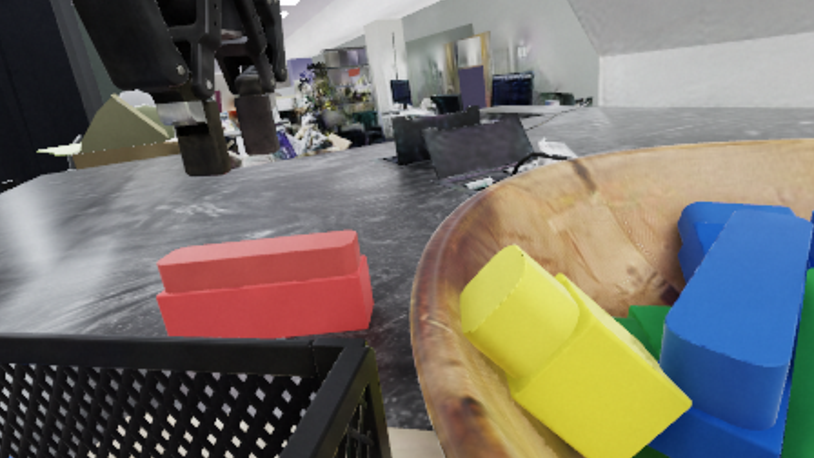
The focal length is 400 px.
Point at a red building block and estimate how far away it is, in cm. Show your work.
Position in the image: (331, 273)
Edge pixels: (156, 300), (368, 278)
Apparent size = √((368 - 156)² + (300 - 278)²) = 213 px
Real size ≈ 13.1 cm
Distance = focal length · real size / apparent size = 400 · 13.1 / 213 = 24.6 cm
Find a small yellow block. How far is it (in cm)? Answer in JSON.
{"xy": [593, 380], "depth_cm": 10.7}
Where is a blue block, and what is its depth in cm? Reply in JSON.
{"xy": [751, 369], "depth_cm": 9.9}
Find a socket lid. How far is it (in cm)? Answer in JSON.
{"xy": [471, 148], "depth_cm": 66.7}
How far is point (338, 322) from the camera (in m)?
0.258
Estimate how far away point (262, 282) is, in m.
0.251
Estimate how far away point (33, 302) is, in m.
0.350
